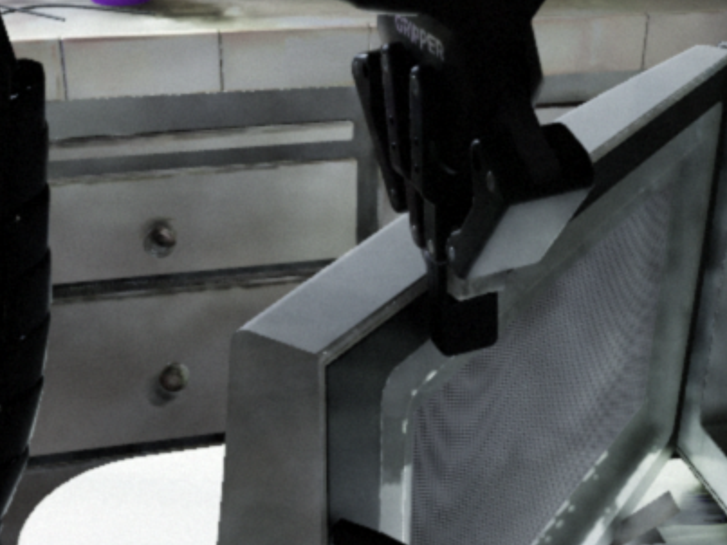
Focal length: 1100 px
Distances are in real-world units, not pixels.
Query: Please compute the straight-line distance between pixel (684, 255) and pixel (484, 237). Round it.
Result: 40 centimeters.
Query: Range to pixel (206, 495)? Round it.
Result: 76 centimeters.
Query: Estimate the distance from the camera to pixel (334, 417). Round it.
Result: 35 centimeters.
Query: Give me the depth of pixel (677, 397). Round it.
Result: 74 centimeters.
